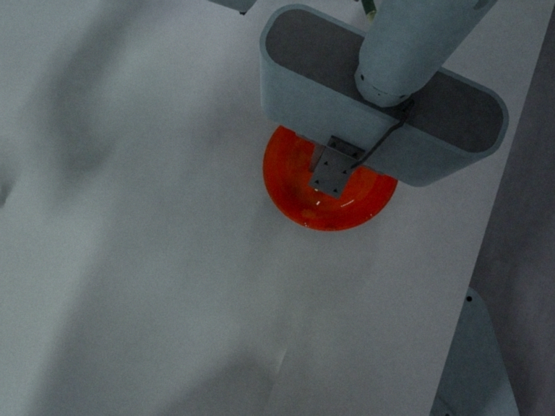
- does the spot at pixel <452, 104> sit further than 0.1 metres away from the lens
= Yes
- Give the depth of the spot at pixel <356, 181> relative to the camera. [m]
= 0.480
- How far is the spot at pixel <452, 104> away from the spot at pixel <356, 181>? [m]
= 0.244
